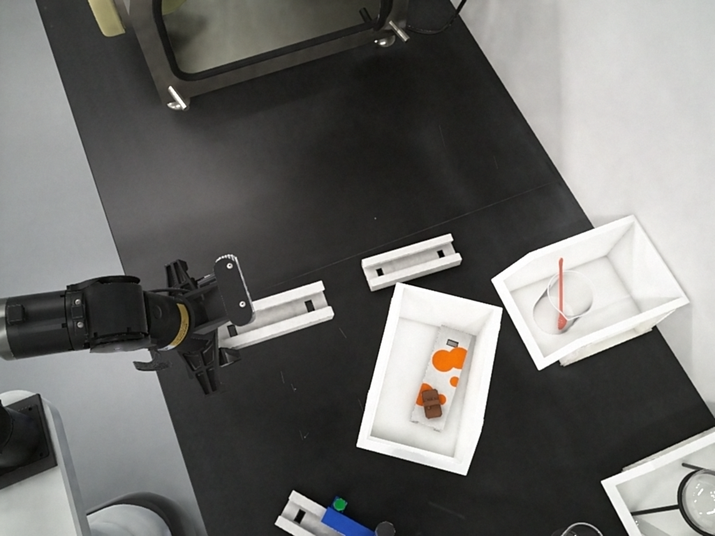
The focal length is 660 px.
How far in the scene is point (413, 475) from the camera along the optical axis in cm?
92.7

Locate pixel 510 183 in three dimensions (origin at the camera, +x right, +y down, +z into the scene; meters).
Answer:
(0.261, -0.143, 1.126)

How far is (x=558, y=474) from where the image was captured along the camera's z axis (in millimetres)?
933

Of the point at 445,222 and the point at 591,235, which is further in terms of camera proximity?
the point at 445,222

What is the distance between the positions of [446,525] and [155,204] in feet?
2.198

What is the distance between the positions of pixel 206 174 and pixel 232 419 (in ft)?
1.373

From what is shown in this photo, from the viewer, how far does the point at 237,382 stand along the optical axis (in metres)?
0.975

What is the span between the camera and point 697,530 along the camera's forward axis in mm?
788

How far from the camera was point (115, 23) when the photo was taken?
1.077m

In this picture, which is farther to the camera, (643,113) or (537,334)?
(537,334)

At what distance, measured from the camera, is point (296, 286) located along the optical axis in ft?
3.409

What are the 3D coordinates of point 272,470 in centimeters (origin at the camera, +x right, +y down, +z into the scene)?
(-11.9, 28.2, 92.5)

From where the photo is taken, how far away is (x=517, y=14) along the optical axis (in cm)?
108.5

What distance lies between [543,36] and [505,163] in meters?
0.214

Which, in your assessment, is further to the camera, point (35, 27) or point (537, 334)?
point (35, 27)

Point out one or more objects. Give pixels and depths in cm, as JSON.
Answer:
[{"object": "clear beaker", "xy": [547, 305], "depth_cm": 95.2}, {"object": "white orange-spotted panel", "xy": [443, 352], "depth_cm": 97.6}, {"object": "white channel", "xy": [415, 267], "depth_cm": 103.5}, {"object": "black tripod stand", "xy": [651, 511], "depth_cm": 85.5}]

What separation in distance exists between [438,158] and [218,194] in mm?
378

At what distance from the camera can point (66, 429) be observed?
166.9 centimetres
